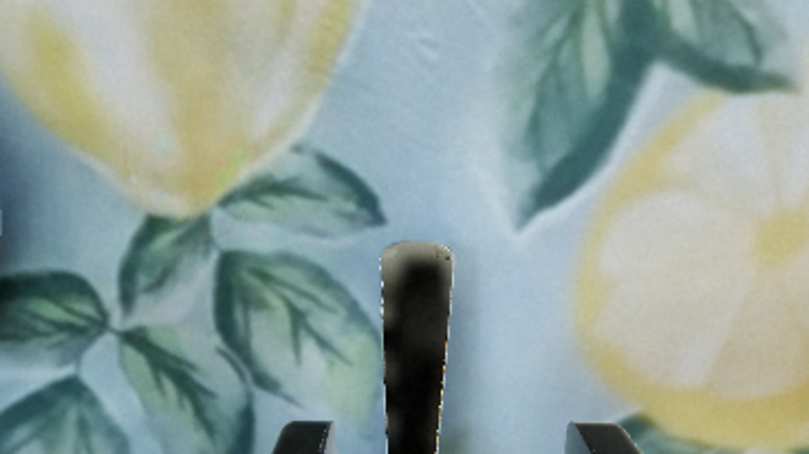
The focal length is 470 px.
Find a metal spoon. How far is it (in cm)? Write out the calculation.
Position in the image: (411, 325)
Edge pixels: (384, 396), (442, 396)
Apparent size = 442 - 384 = 58 px
Actual size ~ 1.0 cm
Depth = focal length * actual size / apparent size = 470 * 1.0 / 58 = 8.1 cm
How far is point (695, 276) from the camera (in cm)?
8.9
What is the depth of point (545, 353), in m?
0.090
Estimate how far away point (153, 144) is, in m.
0.085
